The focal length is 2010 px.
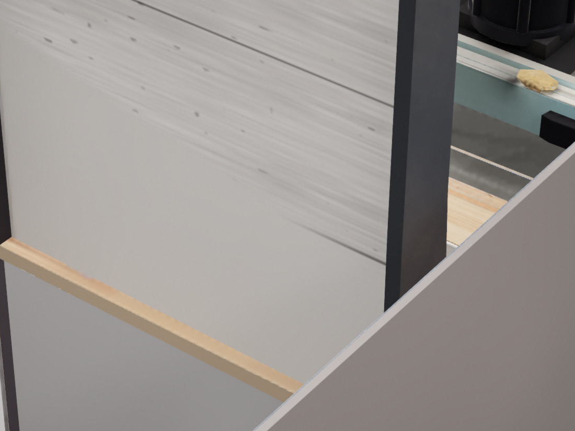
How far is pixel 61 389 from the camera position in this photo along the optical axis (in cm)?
142.4

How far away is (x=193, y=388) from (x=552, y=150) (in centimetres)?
57.2

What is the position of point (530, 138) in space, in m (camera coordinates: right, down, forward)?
(0.218, -0.069, 1.800)

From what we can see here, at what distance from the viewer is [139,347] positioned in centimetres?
134.2

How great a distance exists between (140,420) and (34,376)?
0.101 metres

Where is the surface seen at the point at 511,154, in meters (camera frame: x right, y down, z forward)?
(0.198, -0.054, 1.780)

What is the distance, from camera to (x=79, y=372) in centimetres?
140.0

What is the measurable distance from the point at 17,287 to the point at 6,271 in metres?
0.013

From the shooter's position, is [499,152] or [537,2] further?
[499,152]

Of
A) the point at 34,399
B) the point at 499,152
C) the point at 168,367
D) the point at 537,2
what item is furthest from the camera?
the point at 499,152

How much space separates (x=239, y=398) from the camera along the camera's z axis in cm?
130.2

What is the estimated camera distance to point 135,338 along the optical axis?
1.340 m

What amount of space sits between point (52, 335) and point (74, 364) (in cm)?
2.6

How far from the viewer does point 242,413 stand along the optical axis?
1.308m

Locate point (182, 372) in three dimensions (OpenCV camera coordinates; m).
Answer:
(-0.070, 0.104, 1.326)

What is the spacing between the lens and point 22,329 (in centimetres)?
141.7

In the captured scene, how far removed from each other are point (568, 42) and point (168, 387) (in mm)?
476

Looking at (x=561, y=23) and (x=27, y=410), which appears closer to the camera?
(x=27, y=410)

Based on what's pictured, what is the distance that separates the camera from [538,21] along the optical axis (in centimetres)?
157.8

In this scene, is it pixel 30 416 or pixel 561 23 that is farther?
pixel 561 23

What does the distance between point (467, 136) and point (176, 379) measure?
554 millimetres

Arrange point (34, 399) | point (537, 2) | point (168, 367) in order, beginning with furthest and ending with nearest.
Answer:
point (537, 2) → point (34, 399) → point (168, 367)

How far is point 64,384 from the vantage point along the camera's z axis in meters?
1.419
